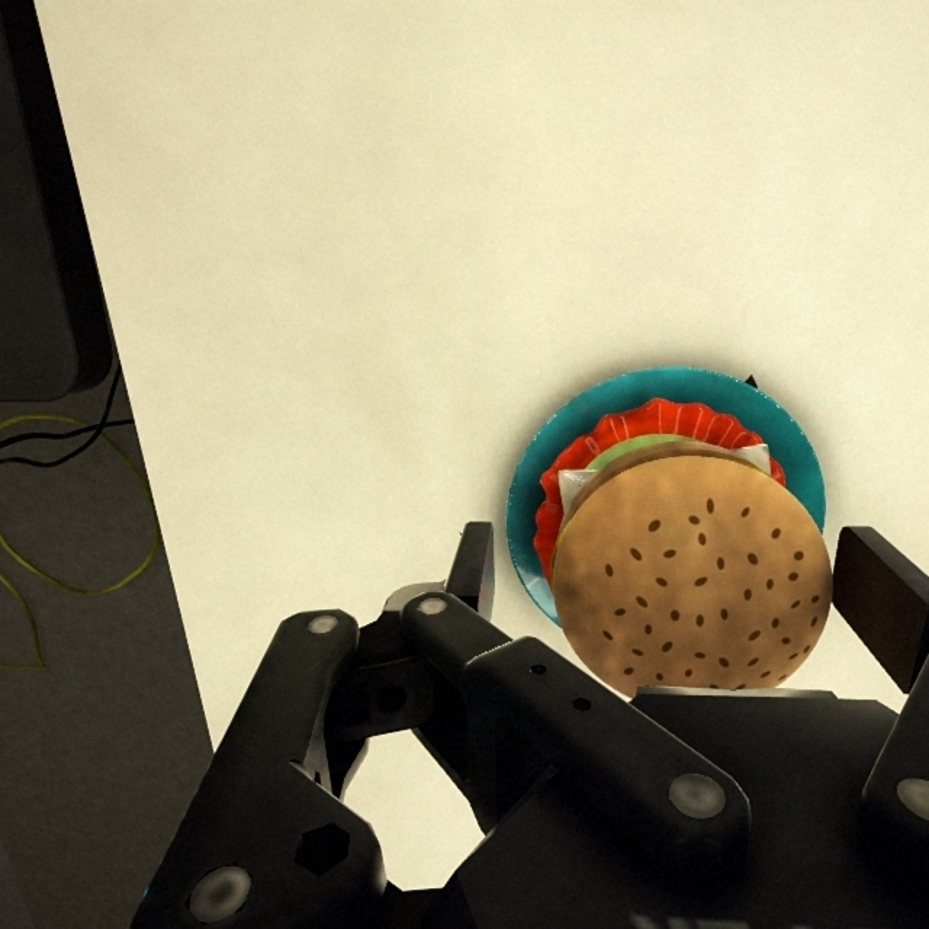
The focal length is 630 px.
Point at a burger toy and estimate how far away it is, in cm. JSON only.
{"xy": [626, 514], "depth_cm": 14.1}
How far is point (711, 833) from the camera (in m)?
0.065
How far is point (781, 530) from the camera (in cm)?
13.9
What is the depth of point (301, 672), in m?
0.095
